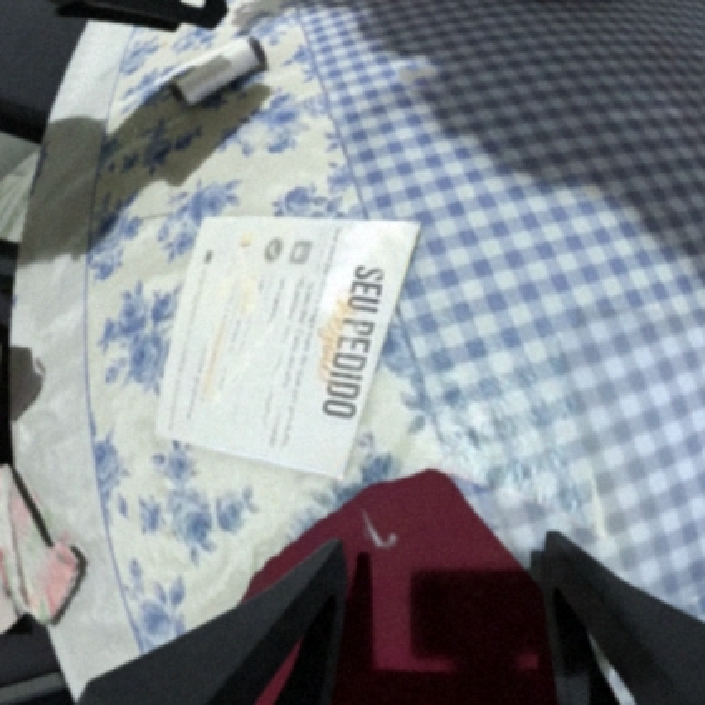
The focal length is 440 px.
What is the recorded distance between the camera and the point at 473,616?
0.384 ft

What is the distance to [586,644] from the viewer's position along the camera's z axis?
2.84 inches

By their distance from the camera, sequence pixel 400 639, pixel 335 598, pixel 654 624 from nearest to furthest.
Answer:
1. pixel 654 624
2. pixel 335 598
3. pixel 400 639

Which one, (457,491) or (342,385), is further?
(342,385)

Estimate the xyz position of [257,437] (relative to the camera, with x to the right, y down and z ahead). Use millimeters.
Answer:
(-36, 31, 162)

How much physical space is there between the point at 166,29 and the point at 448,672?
1.136 feet

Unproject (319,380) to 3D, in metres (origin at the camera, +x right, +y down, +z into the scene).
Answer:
(-0.012, 0.010, 0.164)

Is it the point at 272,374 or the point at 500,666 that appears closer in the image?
the point at 500,666

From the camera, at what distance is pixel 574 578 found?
0.07 m

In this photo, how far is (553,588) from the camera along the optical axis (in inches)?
3.31

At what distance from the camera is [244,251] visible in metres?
0.19

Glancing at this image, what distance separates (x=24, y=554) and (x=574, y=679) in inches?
9.42

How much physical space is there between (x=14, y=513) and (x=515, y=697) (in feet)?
0.78

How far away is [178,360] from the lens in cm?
18.1

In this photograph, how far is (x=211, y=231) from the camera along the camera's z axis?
19.8 centimetres

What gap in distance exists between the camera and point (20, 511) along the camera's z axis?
0.17 metres

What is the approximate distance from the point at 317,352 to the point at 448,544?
0.274 ft
